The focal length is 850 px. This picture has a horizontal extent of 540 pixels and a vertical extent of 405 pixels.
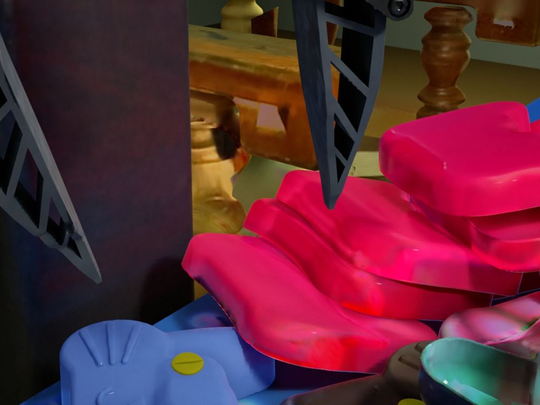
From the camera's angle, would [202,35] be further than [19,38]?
Yes

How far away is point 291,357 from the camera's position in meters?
0.32

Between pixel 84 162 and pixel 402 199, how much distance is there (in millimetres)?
160

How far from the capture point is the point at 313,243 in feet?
1.25

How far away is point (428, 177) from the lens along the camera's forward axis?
381mm

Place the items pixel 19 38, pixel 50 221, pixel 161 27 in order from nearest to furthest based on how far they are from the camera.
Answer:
pixel 50 221
pixel 19 38
pixel 161 27

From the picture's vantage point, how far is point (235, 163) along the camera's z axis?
30.15 inches

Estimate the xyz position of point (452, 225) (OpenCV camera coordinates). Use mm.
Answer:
(82, 11, 380)

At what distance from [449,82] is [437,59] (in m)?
0.04

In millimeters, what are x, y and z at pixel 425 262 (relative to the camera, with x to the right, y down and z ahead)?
(65, 25, 352)

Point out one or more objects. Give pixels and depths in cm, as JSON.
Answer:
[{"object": "pink toy", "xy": [482, 179], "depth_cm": 35.8}]

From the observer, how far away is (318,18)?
212 mm

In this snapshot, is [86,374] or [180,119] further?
[180,119]

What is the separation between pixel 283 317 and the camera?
32.6 cm

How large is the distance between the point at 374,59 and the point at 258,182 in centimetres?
75.9

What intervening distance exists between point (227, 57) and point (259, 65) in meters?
0.03

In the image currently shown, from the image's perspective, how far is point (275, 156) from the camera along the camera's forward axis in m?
0.70

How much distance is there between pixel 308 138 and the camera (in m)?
0.67
